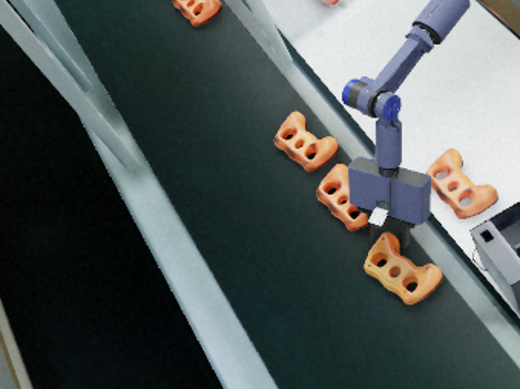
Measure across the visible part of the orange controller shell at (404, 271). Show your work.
True size ≈ 13.9 cm
Opposite edges: (372, 247), (431, 292)
Size in pixels = √((431 - 372)² + (292 - 247)²) = 74 px
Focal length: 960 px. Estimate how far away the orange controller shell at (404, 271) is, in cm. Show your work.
Depth = focal length · true size / size in pixels = 960 · 13.9 / 74 = 180.3 cm
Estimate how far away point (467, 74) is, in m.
1.998
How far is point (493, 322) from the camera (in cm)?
169.1
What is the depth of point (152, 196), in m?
2.163
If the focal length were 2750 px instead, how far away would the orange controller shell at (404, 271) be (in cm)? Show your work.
Depth = focal length · true size / size in pixels = 2750 · 13.9 / 74 = 516.6 cm
